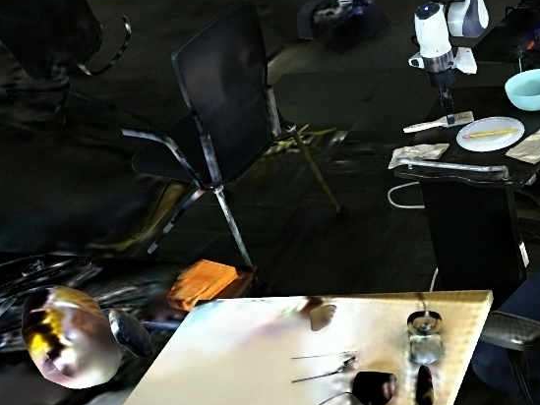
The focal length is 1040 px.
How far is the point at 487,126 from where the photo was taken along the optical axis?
2955 mm

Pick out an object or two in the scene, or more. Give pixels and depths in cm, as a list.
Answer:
- black chair (214, 152): 368.6 cm
- white plate (485, 141): 288.7 cm
- rounded multicoloured container (58, 319): 262.8 cm
- crumpled paper towel (528, 150): 280.2 cm
- paint brush (466, 116): 303.8 cm

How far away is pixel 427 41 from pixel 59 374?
1327mm

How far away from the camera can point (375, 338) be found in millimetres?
2243

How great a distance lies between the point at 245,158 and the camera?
3832 mm

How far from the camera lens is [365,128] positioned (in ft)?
15.38

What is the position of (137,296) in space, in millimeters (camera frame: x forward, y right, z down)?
(2972, -377, 267)

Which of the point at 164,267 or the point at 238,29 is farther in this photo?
the point at 238,29

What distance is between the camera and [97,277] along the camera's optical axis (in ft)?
10.24

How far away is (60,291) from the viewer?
2.73 metres

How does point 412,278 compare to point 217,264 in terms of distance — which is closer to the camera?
point 217,264

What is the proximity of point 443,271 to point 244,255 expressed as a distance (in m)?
0.89

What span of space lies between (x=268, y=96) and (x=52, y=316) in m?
1.46

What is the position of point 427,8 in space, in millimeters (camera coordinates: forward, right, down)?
(2874, 435, -538)

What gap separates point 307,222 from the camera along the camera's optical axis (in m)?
4.14

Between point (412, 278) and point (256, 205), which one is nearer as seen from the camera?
point (412, 278)

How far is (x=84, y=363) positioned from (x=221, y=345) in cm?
40.7

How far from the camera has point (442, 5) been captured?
2930 millimetres
